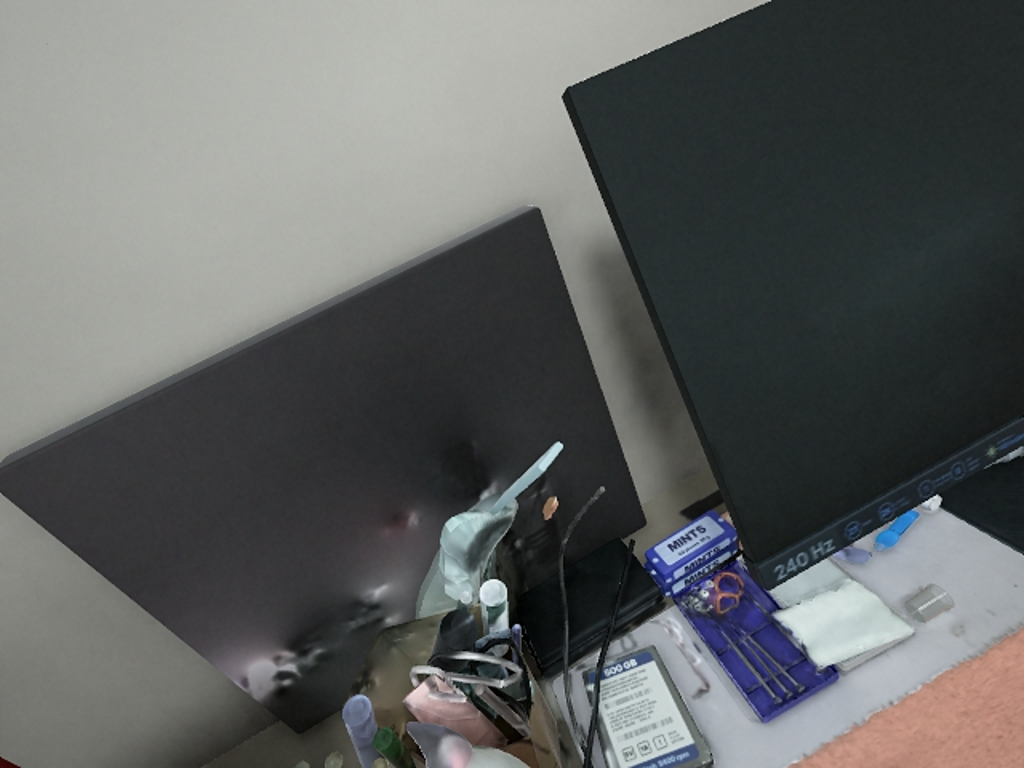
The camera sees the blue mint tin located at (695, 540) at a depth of 492 mm.
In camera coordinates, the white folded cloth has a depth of 402 mm.
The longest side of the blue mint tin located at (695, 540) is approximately 88 mm.
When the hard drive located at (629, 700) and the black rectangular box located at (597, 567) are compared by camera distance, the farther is the black rectangular box.
